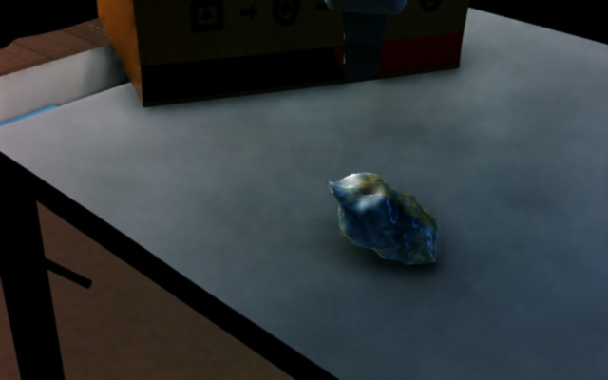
Prompt: Length of the straight line joining the point at (26,329) and the crumpled bag near (382,225)? Report lengths in millimetres. Tell me briefly.
Response: Somewhere around 416 mm.

Prompt: Length of the straight line joining the point at (332,136) and the point at (292,99)? Report lengths in millimetres. Tell me briefly.
Response: Somewhere around 69 mm.

Prompt: Length of the straight line joining the point at (175,248) and the point at (378,350)? Report lengths in millimetres. Tell me briefly.
Response: Somewhere around 134 mm.

Prompt: Length of the straight line joining the point at (227,127) and the point at (516,322)? Report lengths in millimetres. Tell me briefly.
Response: Somewhere around 265 mm.

Prompt: Need the closer of the point at (26,329) and the crumpled bag near (382,225) to the camera. Tell me briefly.
Response: The crumpled bag near (382,225) sits closer.

Prompt: Which is closer: the point at (378,350), the point at (332,136)? Tell me briefly.
Response: The point at (378,350) is the nearer one.

